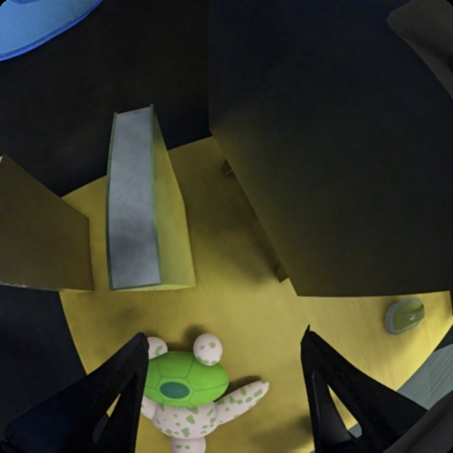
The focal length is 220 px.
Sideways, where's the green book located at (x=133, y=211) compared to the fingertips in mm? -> 68 mm left
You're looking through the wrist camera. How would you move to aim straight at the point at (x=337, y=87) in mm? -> 61 mm right and 121 mm up
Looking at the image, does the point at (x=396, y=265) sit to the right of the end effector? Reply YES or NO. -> YES
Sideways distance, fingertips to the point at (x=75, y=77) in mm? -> 253 mm left
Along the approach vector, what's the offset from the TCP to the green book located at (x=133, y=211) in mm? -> 81 mm
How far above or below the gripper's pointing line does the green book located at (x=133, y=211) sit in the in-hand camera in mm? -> 37 mm up
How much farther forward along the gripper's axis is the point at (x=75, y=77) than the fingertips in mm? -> 260 mm
